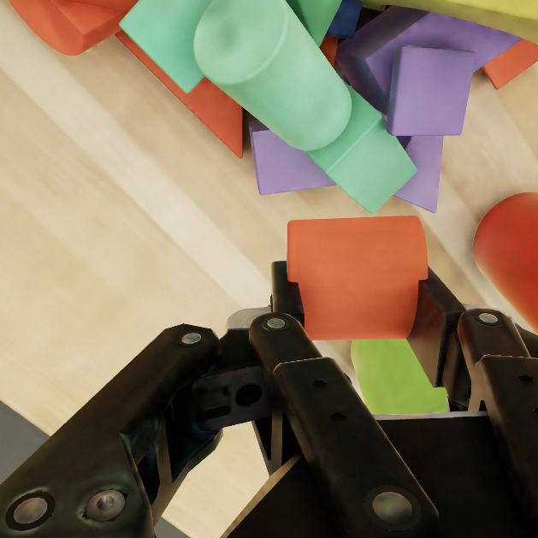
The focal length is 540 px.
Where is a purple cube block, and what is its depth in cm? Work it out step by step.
Location: (420, 100)
Edge pixels: (426, 135), (435, 47)
Span in pixels = √((435 - 426)² + (135 - 47)²) = 88 px
Physical span ≈ 3.7 cm
Depth = focal length · physical span / span in pixels = 540 · 3.7 / 88 = 22.7 cm
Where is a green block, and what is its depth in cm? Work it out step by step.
Location: (296, 79)
Edge pixels: (232, 98), (313, 40)
Span in pixels = √((313 - 232)² + (98 - 40)²) = 100 px
Physical span ≈ 3.8 cm
Depth = focal length · physical span / span in pixels = 540 · 3.8 / 100 = 20.5 cm
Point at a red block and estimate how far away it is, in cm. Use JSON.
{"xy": [65, 23], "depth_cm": 23.2}
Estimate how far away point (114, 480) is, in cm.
7.7
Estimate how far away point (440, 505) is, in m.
0.076
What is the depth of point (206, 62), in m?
0.191
